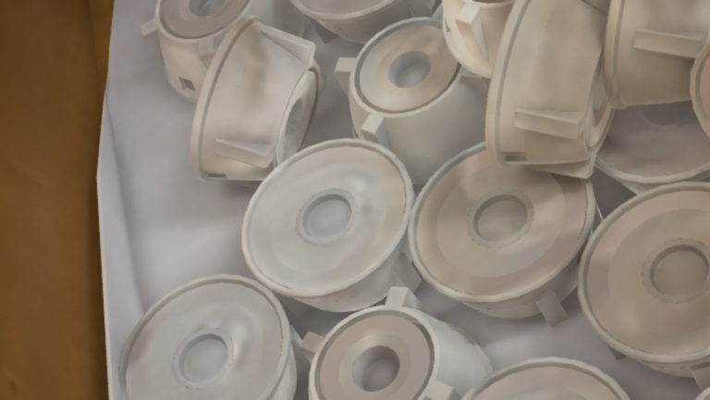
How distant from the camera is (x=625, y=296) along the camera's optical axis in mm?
317

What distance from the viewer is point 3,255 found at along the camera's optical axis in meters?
0.359

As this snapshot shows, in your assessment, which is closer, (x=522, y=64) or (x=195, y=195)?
(x=522, y=64)

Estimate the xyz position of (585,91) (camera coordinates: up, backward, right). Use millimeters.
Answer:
(20, -312, 42)

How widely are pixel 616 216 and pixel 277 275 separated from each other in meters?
0.071

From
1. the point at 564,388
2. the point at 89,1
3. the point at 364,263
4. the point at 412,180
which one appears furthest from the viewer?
the point at 89,1

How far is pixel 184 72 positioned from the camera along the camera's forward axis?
1.325 feet

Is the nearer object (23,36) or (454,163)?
(454,163)

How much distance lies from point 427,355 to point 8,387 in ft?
0.276

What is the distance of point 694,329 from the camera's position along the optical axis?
0.308 m

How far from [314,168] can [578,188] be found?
6.0cm

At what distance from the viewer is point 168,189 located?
39.8 cm

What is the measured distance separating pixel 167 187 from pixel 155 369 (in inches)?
2.47

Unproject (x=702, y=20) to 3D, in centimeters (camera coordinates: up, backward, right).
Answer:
(3.3, -30.9, 6.3)

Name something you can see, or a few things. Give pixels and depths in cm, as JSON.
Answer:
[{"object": "white tapered cylinder", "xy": [259, 130], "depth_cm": 36.4}]

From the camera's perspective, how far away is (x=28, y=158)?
15.14 inches

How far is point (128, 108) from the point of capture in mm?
418

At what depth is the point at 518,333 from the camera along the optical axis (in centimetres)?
34.1
